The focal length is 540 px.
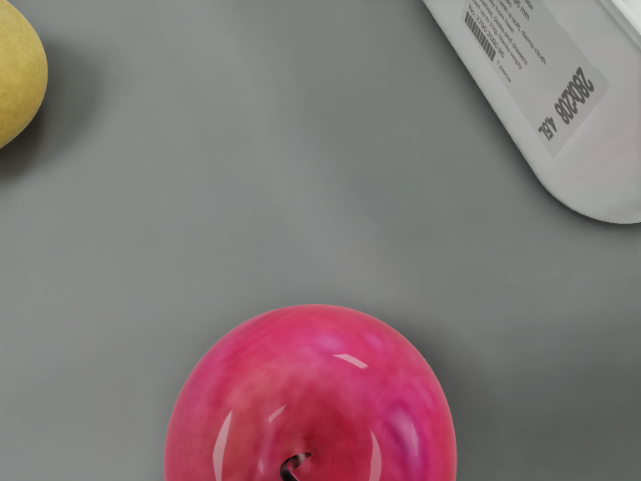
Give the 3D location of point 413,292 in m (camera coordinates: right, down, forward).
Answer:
(0.036, 0.020, 0.209)

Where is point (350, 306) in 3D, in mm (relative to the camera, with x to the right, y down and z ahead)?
(11, 26, 207)

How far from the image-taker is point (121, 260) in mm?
210

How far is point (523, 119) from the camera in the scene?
0.207 meters

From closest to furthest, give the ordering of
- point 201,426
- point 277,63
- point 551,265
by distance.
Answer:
1. point 201,426
2. point 551,265
3. point 277,63

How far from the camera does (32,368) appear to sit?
0.644 feet

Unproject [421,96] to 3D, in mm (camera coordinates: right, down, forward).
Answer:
(45, -64, 238)

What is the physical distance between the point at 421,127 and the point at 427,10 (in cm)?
6.3

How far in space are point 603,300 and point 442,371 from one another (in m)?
0.071

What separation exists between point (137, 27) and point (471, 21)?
0.148 m

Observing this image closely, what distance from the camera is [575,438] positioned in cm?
19.3

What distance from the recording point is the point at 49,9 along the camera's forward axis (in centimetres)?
24.8

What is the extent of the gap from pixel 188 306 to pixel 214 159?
0.063 meters

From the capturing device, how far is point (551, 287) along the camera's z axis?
21.1 centimetres

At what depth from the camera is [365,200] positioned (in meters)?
0.221

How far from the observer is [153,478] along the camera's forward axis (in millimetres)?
186

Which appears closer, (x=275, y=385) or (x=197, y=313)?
(x=275, y=385)

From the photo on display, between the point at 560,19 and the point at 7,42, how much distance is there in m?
0.185

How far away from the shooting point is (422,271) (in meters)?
0.212

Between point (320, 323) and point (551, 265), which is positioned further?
point (551, 265)

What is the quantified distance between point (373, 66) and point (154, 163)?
0.106 m

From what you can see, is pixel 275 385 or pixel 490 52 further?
pixel 490 52

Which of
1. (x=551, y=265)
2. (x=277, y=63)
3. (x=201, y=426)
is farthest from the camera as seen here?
(x=277, y=63)
